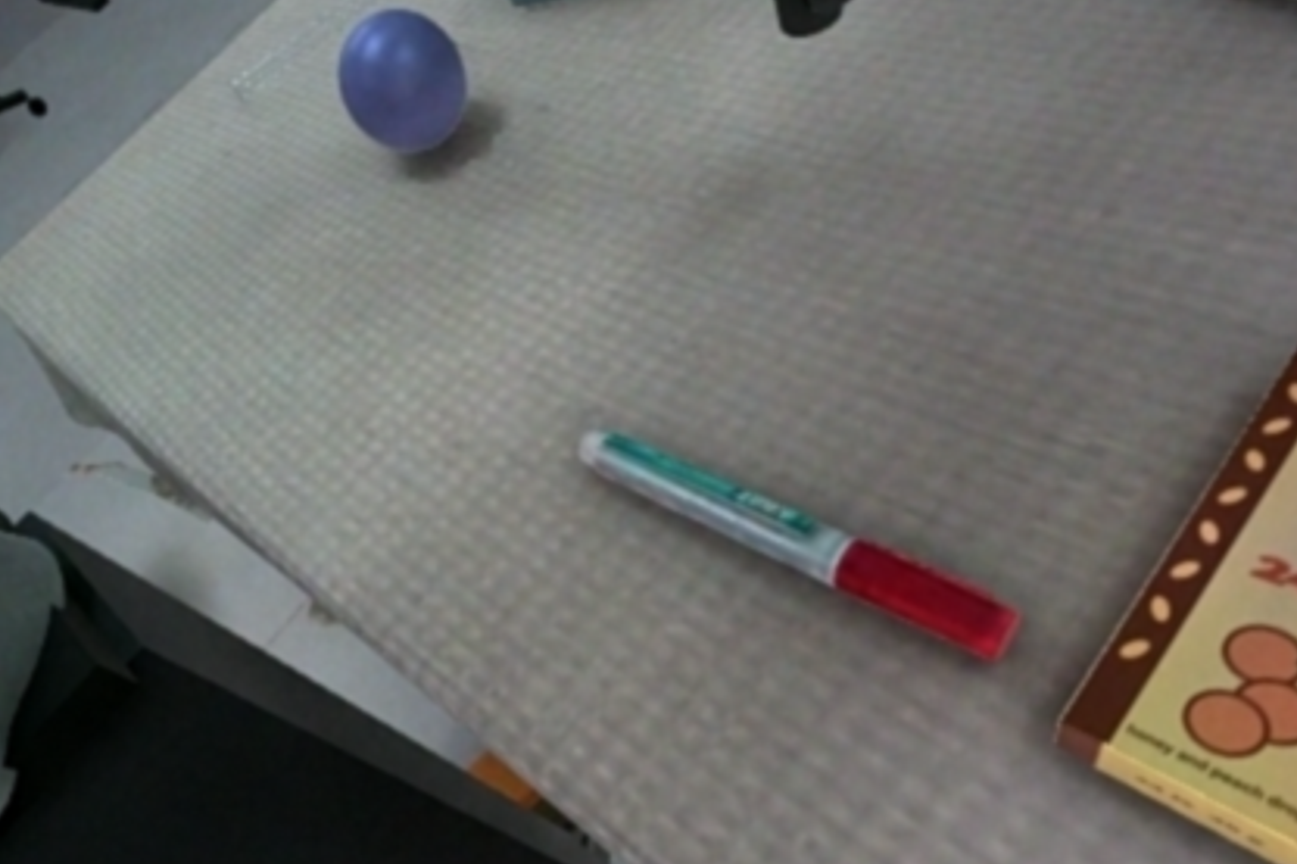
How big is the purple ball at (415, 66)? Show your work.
Actual size ≈ 6.2 cm
Endpoints: (358, 124), (448, 34)
Size in the image = √((448 − 358)² + (124 − 34)²) = 127 px
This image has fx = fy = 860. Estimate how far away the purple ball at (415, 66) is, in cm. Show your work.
Depth = focal length × actual size / size in the image = 860 × 6.2 / 127 = 42.0 cm
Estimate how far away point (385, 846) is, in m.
0.52
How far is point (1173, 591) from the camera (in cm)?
20.1
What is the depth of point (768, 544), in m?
0.25
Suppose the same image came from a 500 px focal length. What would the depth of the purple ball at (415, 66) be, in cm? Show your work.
Depth = focal length × actual size / size in the image = 500 × 6.2 / 127 = 24.4 cm
